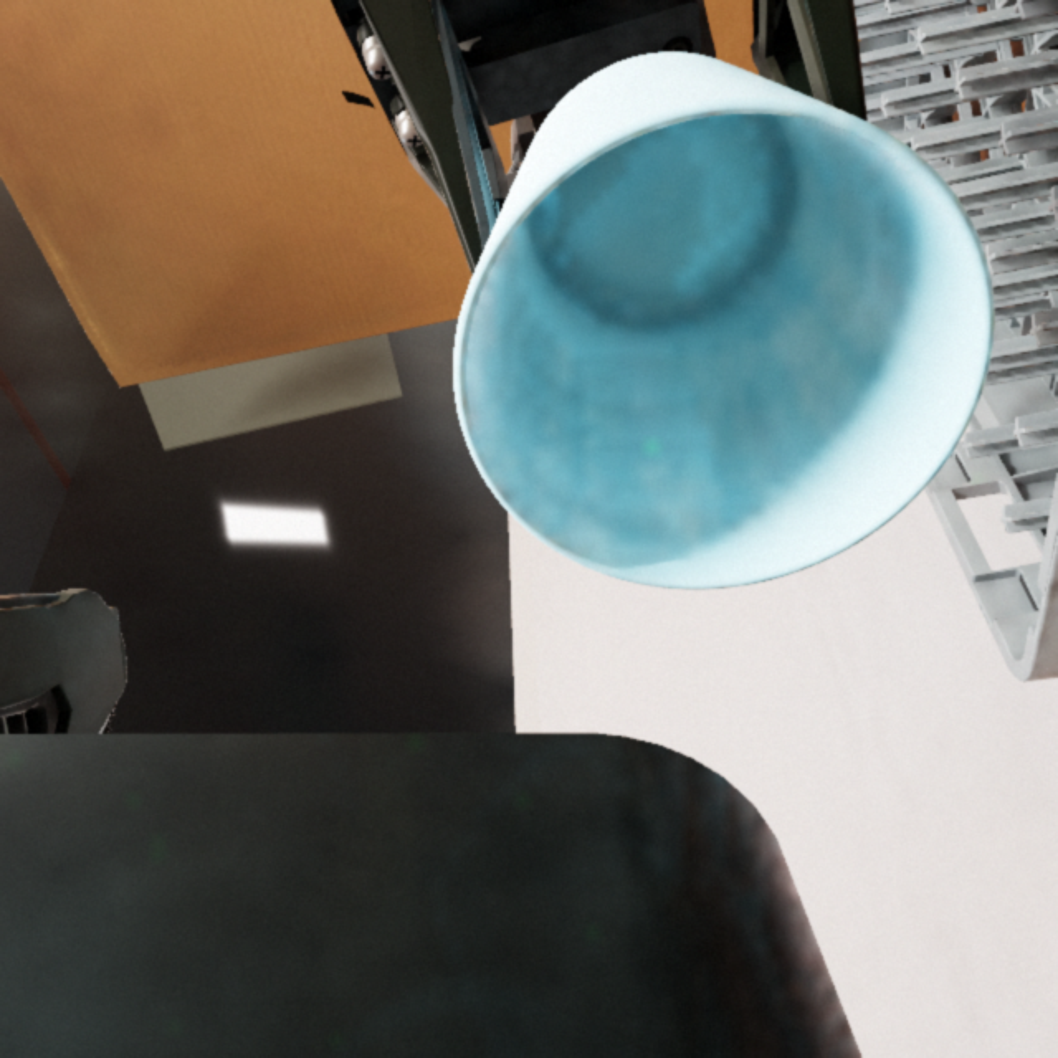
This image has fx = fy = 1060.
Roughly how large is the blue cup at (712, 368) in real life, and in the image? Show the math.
True size ≈ 7.6 cm
Opposite edges: (622, 580), (826, 104)
Size in the image = √((826 − 622)² + (580 − 104)²) = 518 px
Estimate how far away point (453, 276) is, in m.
1.03
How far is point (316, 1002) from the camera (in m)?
0.02
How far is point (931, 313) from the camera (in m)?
0.16
